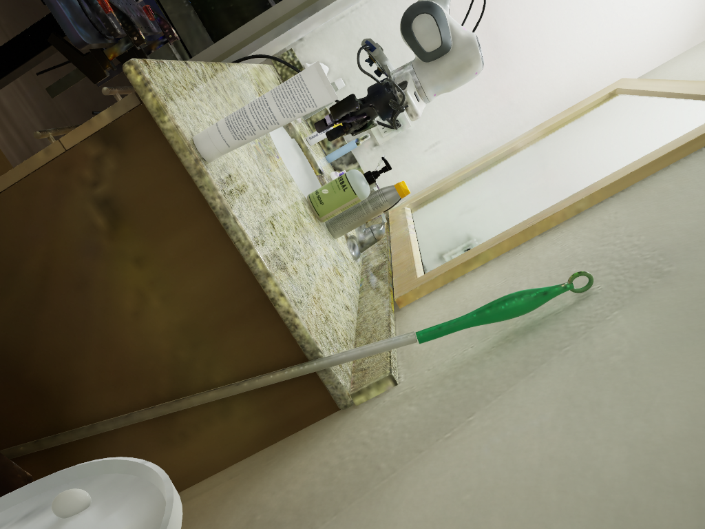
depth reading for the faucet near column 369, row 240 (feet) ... 6
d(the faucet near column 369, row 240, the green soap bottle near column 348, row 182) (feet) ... 1
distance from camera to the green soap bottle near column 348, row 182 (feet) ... 5
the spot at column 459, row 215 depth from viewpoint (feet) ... 5
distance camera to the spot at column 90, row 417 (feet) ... 4
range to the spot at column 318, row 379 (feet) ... 3
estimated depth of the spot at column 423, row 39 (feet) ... 4
